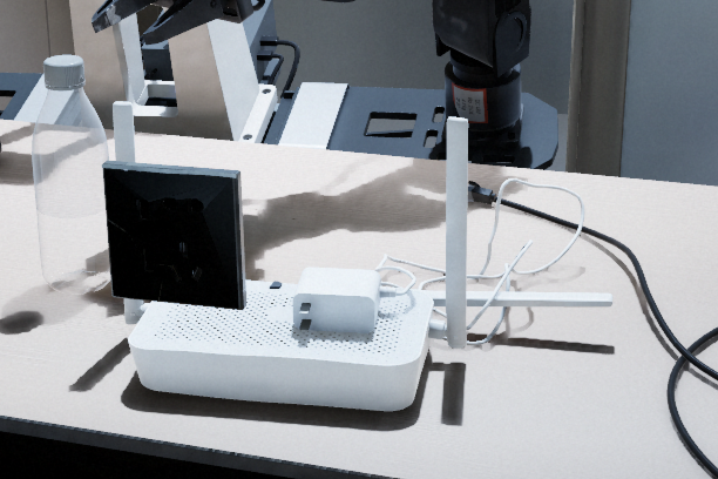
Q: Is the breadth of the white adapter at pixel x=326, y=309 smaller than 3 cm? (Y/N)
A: N.
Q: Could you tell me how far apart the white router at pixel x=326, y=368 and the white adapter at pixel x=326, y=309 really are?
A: Straight line: 4.7 cm.
